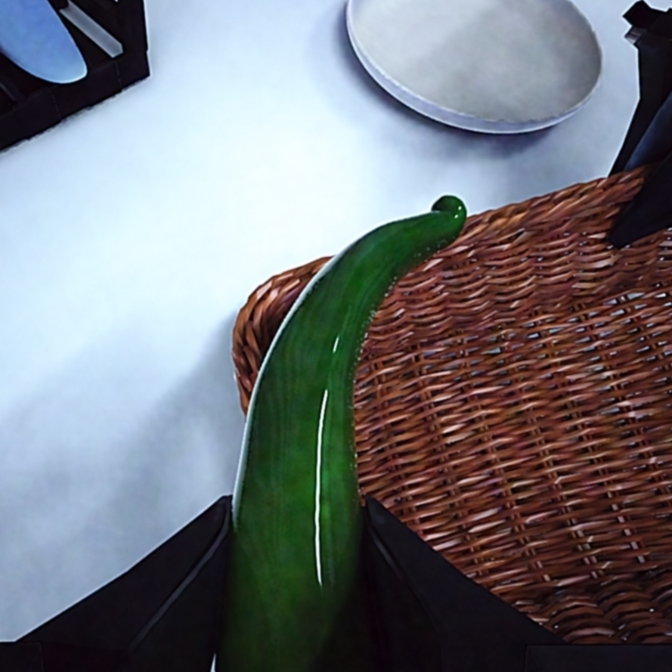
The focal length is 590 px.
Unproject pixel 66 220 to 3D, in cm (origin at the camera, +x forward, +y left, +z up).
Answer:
(33.3, 15.5, 6.7)

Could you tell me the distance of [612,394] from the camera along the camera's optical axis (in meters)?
0.269

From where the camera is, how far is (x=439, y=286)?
274 mm

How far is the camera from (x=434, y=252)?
0.542 feet

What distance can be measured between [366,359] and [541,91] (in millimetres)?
276

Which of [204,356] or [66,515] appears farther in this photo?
[204,356]

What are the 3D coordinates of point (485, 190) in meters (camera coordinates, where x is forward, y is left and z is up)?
(0.393, -0.100, 0.097)

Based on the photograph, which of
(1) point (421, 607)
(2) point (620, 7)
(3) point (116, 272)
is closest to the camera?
(1) point (421, 607)

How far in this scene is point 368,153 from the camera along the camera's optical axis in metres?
0.393

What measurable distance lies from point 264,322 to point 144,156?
0.175m

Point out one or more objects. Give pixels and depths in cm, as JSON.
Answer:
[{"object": "green vegetable", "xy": [321, 625], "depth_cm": 9.6}, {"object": "white plate", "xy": [509, 44], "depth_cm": 46.4}]

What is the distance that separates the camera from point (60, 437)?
27.8cm

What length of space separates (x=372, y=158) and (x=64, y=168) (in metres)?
0.194

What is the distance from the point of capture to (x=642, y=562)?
0.247 metres

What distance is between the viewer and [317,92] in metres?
0.412

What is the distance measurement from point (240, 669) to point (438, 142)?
37.5 cm

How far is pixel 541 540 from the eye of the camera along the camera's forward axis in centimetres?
25.3

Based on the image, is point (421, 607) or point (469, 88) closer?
point (421, 607)
